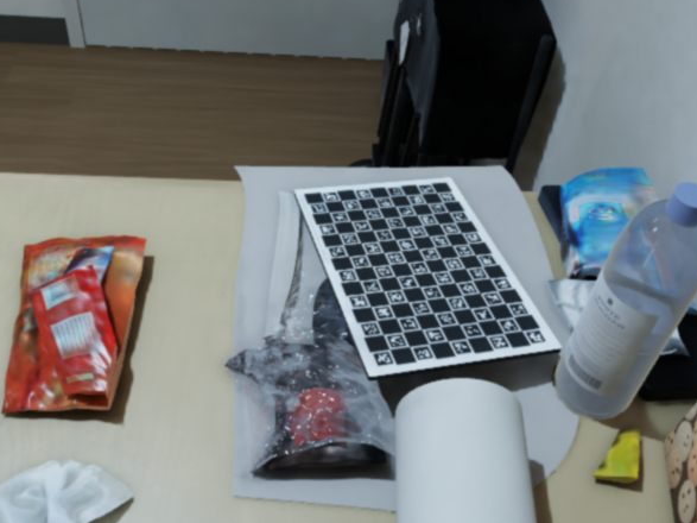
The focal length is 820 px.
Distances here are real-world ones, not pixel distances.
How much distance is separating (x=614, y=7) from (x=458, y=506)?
0.873m

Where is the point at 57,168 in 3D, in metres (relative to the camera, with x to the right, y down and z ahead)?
(-0.733, -0.235, 2.076)

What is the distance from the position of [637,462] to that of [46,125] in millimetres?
1866

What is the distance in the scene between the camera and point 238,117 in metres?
2.281

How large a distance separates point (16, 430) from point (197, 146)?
4.945 feet

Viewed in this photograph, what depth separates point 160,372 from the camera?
80.3cm

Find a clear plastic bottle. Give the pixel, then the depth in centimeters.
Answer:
(622, 346), 72.0 centimeters

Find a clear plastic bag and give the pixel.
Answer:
(312,389)

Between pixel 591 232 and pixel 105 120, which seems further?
pixel 105 120

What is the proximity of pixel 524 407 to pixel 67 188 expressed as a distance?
0.575m

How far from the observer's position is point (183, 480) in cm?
72.7

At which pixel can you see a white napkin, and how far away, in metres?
(80, 496), 0.695 metres

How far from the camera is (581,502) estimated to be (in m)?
0.746

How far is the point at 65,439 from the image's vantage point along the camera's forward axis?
74.5 cm

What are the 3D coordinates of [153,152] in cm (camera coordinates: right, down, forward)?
(-50.8, -28.3, 214.8)

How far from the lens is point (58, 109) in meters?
2.235

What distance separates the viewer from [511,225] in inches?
38.31

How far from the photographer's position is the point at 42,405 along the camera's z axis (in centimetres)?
75.2

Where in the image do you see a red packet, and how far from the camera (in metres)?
(76, 306), 0.784 metres

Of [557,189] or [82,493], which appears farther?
[557,189]

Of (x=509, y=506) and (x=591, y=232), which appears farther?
(x=591, y=232)
